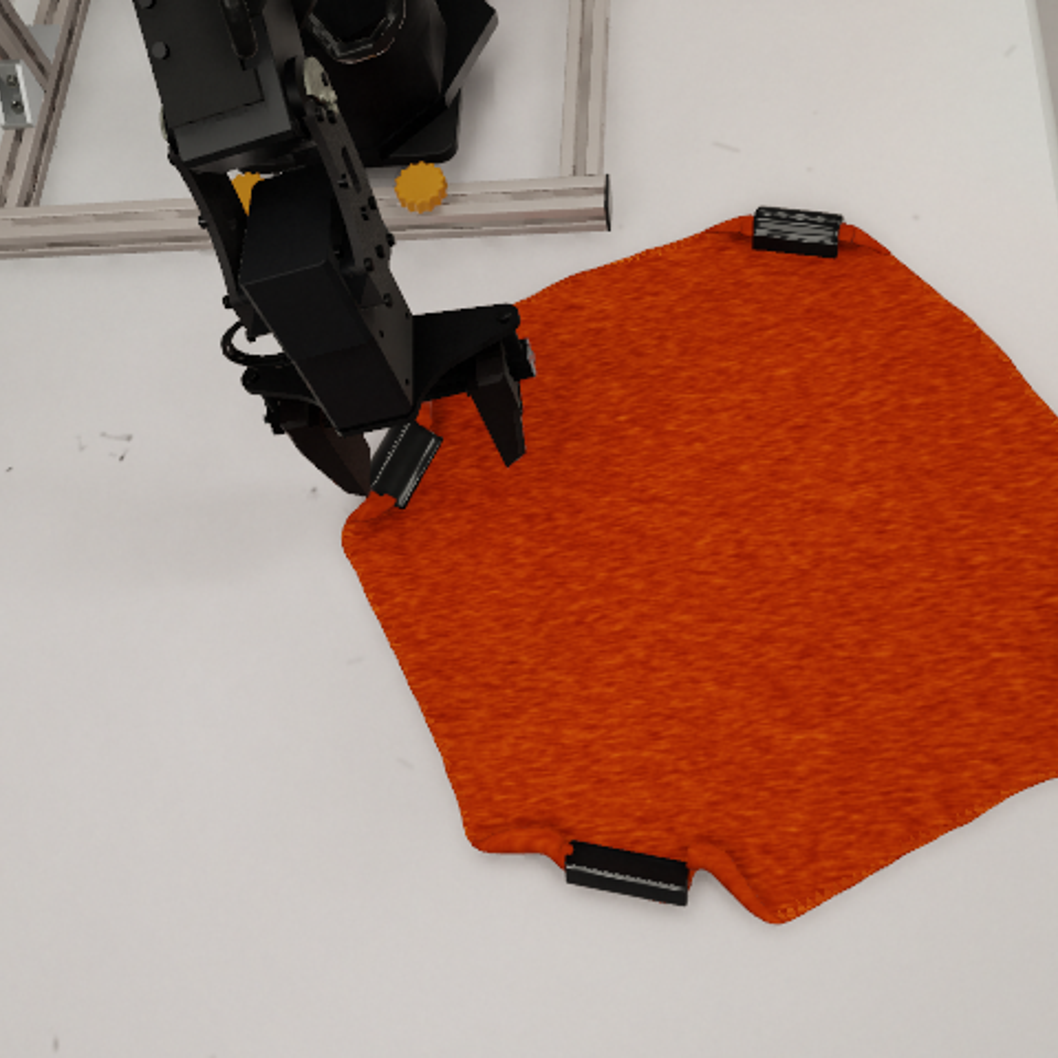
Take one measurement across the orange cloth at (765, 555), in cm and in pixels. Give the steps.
Real size ≈ 30.3 cm
Endpoints: (425, 722), (1056, 414)
Apparent size = √((1056 − 425)² + (722 − 414)²) = 702 px
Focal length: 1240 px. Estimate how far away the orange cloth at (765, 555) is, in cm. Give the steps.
Depth = focal length × real size / apparent size = 1240 × 30.3 / 702 = 53.5 cm
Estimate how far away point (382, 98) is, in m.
0.60
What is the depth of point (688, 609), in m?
0.53
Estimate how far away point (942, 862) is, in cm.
47.8
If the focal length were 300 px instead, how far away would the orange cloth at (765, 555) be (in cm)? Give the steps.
Depth = focal length × real size / apparent size = 300 × 30.3 / 702 = 12.9 cm
